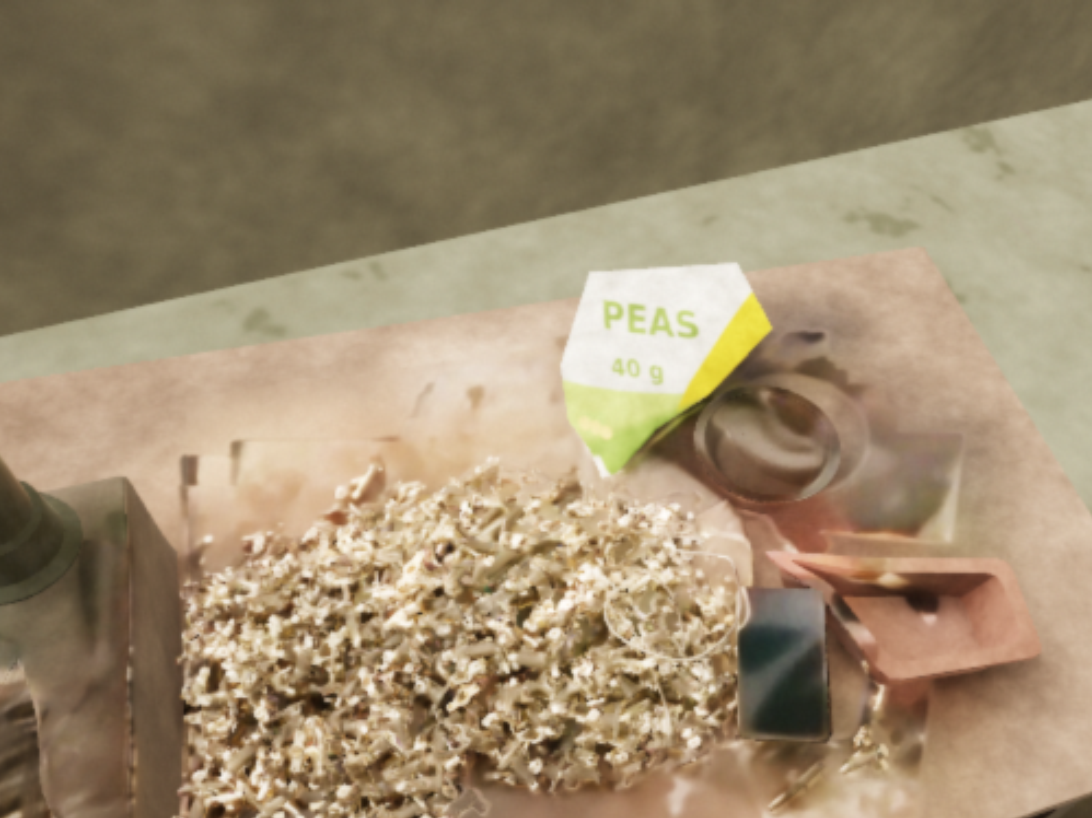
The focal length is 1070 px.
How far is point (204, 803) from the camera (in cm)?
93.6
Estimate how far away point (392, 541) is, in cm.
106.8
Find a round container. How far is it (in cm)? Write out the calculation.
Location: (751, 460)
Opposite edges: (694, 445), (839, 445)
Apparent span = 839 - 694 = 145 px
True span: about 16.8 cm
Depth = focal length * true span / apparent span = 1070 * 16.8 / 145 = 124.0 cm
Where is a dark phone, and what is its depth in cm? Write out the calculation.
Location: (775, 626)
Opposite edges: (783, 588), (783, 741)
Apparent span = 741 - 588 = 153 px
True span: about 14.9 cm
Depth = focal length * true span / apparent span = 1070 * 14.9 / 153 = 104.2 cm
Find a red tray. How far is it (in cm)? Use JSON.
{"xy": [913, 622], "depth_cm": 113.7}
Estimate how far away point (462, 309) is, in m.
2.486
